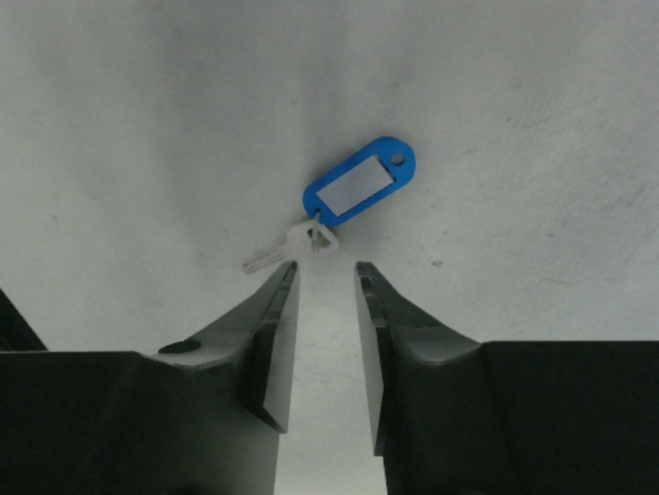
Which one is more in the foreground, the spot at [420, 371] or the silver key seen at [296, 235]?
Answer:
the spot at [420, 371]
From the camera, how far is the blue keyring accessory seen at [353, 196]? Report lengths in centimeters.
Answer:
16.1 cm
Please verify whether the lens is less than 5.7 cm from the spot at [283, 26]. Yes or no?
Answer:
no
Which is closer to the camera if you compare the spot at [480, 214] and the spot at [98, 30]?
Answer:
the spot at [98, 30]
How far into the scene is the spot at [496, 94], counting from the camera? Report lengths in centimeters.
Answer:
13.6 cm
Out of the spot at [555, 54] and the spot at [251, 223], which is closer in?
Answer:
the spot at [555, 54]
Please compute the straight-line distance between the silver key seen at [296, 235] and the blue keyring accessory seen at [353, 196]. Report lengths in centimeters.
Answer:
3.2 cm
